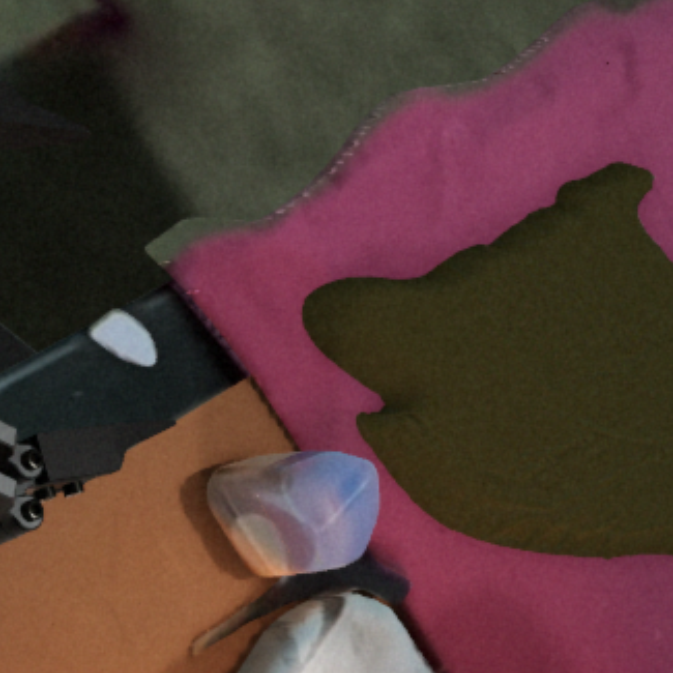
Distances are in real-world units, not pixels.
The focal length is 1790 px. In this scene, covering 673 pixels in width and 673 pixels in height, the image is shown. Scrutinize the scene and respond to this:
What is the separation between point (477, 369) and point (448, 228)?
0.078 metres

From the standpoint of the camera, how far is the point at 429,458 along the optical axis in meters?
0.844

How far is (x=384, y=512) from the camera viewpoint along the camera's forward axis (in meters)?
0.833

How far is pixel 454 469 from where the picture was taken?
848 mm

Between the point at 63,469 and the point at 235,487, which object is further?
the point at 235,487

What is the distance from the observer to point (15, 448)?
0.438 m

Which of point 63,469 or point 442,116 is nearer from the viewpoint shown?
point 63,469

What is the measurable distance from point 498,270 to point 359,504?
0.187 m

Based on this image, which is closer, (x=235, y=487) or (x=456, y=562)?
(x=235, y=487)

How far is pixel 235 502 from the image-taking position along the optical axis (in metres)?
0.771

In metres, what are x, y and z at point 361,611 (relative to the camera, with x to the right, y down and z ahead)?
(0.011, 0.121, 0.785)

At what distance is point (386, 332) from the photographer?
0.849 metres

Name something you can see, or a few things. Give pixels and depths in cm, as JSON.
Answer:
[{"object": "translucent plastic case", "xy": [276, 560], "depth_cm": 76.8}, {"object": "green fabric garment", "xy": [626, 369], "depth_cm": 93.3}]

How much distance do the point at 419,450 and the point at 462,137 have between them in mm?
176

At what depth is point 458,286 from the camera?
2.900ft

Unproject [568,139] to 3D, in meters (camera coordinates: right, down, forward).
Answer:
(0.125, -0.106, 0.974)

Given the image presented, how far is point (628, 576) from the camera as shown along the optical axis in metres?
0.907

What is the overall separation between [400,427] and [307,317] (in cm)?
6.7
